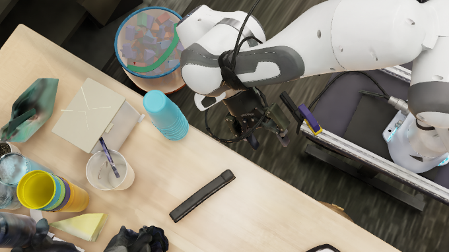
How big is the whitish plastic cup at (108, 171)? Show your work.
True size: about 12.6 cm
Endpoints: (91, 156), (127, 187)
Size in the image = sqrt((127 - 91)^2 + (187 - 156)^2) = 48 px
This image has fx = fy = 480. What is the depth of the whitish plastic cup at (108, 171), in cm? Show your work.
Depth = focal length * true size / size in the image = 480 * 12.6 / 48 = 126.0 cm
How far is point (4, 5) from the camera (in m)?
1.682
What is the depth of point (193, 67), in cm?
82.5
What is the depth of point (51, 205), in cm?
107.8
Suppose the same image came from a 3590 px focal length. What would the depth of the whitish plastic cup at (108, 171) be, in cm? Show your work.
Depth = focal length * true size / size in the image = 3590 * 12.6 / 48 = 942.4 cm
